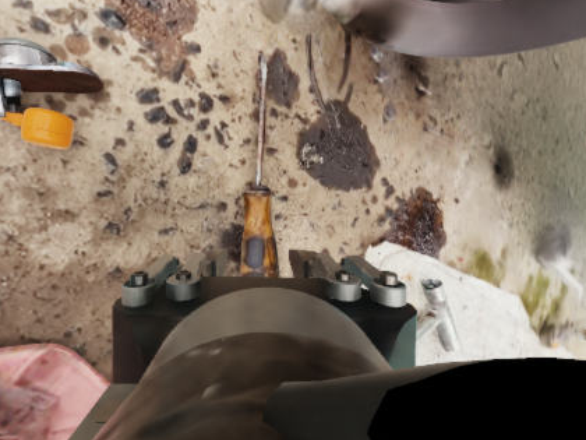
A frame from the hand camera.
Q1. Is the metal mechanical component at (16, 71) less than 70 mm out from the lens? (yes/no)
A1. no

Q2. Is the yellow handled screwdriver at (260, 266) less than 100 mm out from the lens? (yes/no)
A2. no

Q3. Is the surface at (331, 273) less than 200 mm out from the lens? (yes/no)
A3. yes

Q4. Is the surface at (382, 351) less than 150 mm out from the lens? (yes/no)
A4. yes

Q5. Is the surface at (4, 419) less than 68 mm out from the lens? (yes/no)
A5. no

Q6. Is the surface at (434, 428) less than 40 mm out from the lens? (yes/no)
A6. yes

